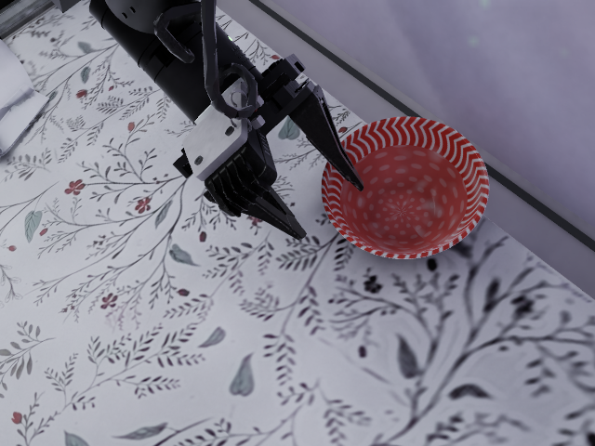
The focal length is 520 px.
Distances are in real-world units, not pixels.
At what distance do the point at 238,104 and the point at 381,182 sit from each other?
178 mm

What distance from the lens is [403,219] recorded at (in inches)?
16.39

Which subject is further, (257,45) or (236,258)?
(257,45)

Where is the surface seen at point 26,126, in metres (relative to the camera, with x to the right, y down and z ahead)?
(-0.278, -0.099, 0.537)

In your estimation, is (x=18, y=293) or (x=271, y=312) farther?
(x=18, y=293)

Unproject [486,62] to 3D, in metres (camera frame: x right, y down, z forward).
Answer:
(0.147, -0.124, 0.408)

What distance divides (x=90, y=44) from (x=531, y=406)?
0.554m

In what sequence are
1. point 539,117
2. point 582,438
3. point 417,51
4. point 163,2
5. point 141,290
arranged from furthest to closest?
point 417,51, point 141,290, point 539,117, point 582,438, point 163,2

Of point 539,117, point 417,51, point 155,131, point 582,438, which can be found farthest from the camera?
point 155,131

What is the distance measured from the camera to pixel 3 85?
0.573m

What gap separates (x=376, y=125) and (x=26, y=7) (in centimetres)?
50.3

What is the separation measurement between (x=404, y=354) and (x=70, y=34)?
50.7 cm

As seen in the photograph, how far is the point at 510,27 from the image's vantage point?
36.5 centimetres

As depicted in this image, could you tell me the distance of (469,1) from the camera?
1.243 feet

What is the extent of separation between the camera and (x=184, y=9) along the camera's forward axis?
265 millimetres

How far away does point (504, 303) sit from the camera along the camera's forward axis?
38.2 centimetres

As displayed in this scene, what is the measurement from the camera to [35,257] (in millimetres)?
467

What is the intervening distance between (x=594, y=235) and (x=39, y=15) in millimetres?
666

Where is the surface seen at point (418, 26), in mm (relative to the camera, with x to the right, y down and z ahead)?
(102, -166, 443)

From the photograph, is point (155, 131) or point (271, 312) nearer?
point (271, 312)

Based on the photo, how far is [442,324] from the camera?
382 mm

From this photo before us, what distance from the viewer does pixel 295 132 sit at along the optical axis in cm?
48.2

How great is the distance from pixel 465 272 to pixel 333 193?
0.381 feet
